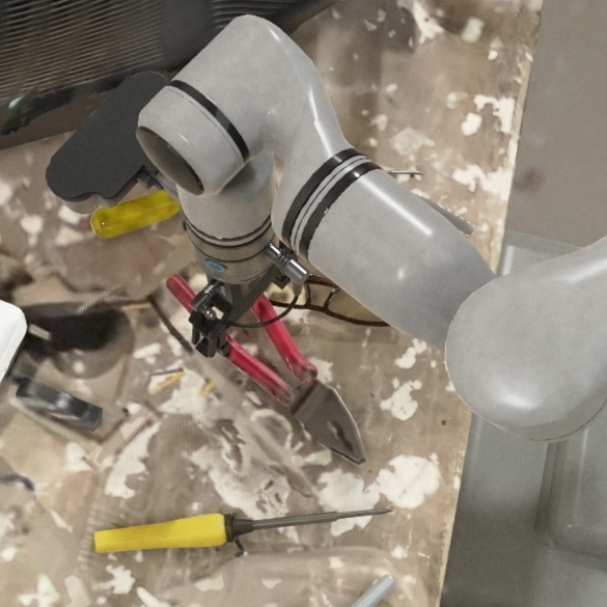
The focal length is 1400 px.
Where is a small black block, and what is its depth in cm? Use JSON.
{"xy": [33, 397], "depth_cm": 105.3}
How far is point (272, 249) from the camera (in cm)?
86.0
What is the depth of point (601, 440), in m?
1.525
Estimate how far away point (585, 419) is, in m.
0.641
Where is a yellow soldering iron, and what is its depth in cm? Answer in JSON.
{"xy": [199, 525], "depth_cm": 102.0}
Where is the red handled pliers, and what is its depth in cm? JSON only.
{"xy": [311, 410], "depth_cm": 106.4}
